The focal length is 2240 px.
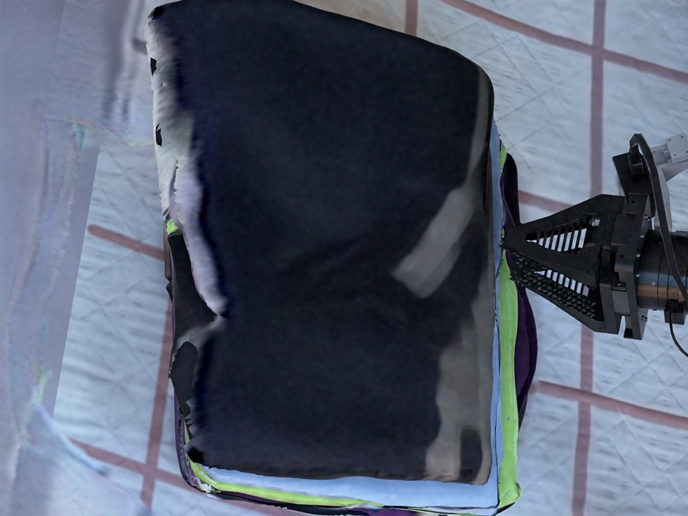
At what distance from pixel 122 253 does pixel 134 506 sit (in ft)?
0.65

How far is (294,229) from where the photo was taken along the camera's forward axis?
1589 mm

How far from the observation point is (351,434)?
60.72 inches

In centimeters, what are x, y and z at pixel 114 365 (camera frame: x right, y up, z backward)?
(-16.8, -7.9, -164.2)

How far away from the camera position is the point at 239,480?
5.051 ft

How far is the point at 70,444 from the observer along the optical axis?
1603 millimetres

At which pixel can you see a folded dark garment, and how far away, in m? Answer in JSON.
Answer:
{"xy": [380, 174], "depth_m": 1.634}

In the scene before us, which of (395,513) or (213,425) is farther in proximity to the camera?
(395,513)

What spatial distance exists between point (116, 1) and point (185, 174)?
0.25 m

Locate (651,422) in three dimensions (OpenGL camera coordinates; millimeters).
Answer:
(246, -132, -1797)

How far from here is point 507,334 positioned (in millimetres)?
1680

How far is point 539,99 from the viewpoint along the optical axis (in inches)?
74.38

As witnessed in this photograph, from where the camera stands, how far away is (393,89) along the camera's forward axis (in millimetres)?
1669

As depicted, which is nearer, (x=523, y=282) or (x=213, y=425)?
(x=213, y=425)

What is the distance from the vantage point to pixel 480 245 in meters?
1.65

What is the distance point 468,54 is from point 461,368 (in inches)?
15.03

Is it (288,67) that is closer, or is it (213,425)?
(213,425)

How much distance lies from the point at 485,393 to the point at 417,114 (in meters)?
0.22
